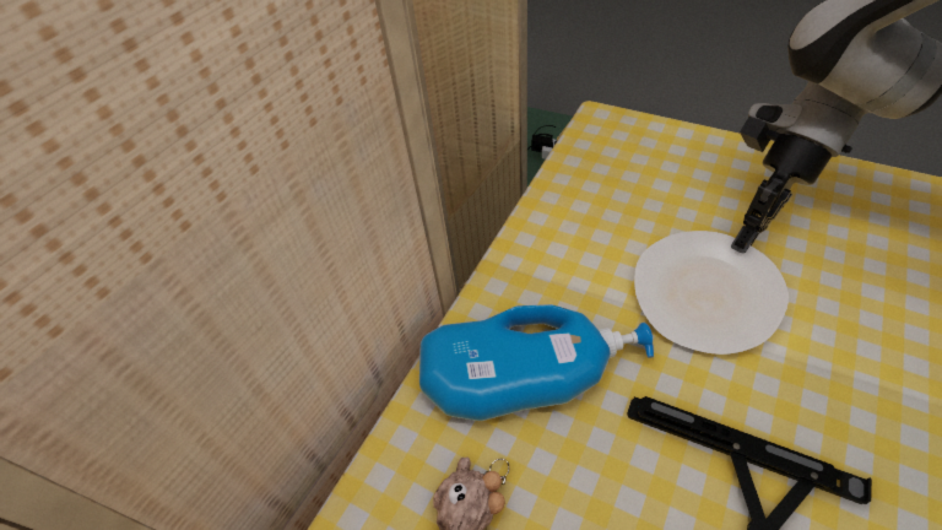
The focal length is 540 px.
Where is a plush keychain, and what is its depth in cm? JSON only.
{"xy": [455, 504], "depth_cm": 59.3}
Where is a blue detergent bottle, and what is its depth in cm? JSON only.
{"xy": [449, 353], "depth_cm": 69.6}
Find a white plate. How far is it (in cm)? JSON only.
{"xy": [700, 292], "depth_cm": 79.1}
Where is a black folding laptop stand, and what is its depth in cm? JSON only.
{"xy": [817, 474], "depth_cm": 61.4}
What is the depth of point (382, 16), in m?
0.489
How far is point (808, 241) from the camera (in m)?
0.845
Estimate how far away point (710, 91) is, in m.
2.301
